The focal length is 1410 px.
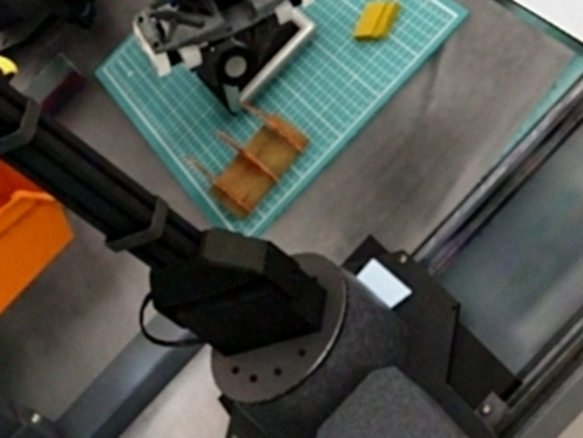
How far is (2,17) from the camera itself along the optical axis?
176.8cm

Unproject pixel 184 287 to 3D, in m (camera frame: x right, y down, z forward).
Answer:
(-0.073, 0.047, 0.962)

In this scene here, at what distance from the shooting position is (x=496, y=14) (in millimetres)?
1222

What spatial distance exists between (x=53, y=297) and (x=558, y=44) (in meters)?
0.577

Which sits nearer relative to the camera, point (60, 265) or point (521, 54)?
point (521, 54)

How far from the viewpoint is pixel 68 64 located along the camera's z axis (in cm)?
162.4

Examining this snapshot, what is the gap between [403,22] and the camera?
1.299 metres

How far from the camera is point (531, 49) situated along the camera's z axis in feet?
3.829

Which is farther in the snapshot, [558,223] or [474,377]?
[558,223]

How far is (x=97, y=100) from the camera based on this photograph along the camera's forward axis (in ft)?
5.216

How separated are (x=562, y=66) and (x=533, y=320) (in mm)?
236

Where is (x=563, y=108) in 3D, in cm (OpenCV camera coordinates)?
(20.9, -8.5, 107.7)

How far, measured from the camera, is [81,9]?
1.568 metres

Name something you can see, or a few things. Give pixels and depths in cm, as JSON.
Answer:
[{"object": "yellow block", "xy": [376, 17], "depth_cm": 131.2}]

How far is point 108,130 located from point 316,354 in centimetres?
63.3

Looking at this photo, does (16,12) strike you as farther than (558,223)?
Yes

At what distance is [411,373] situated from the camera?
39.89 inches

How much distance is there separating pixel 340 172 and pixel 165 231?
34.8cm
